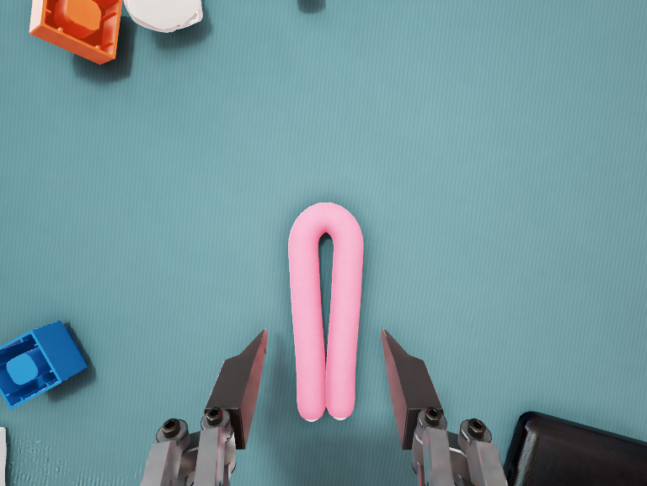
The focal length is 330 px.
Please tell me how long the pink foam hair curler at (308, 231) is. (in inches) It measures roughly 4.5 in.
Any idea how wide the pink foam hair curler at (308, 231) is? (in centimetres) Around 3.7 cm, I'd say.
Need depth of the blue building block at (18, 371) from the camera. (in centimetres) 17.5 cm or so.
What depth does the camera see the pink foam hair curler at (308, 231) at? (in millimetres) It's about 178 mm away.
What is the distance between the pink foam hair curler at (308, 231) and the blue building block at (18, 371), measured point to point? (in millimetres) Roughly 170 mm.
